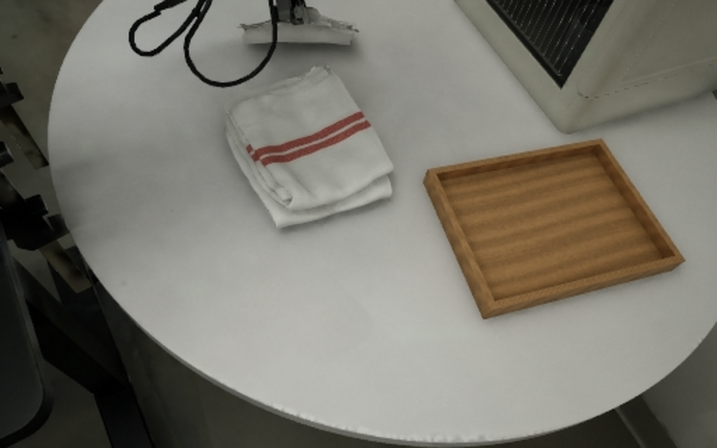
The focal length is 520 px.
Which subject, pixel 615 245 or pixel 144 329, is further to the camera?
pixel 615 245

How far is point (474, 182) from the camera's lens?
0.619 m

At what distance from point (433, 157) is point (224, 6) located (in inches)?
15.28

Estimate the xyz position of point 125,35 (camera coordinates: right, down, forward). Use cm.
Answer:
(-31.5, -25.5, 70.1)

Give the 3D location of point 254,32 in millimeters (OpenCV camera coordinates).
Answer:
(-134, -246, 666)

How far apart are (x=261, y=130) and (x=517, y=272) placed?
0.324 metres

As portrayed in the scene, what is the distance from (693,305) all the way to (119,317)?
1167mm

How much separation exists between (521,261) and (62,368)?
2.501 feet

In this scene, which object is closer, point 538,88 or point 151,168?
point 151,168

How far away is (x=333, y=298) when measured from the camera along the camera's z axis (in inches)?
20.82

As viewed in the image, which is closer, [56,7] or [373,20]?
[373,20]

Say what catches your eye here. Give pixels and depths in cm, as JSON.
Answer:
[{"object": "white towel", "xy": [376, 189], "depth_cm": 58.2}, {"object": "wooden tray", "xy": [607, 161], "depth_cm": 64.5}]

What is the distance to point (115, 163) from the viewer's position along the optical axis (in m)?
0.589

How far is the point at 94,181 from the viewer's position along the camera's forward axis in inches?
22.57

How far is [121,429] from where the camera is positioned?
1018 millimetres

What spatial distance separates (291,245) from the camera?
556 mm

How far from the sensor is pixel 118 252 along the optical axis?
531mm

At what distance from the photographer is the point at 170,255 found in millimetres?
535
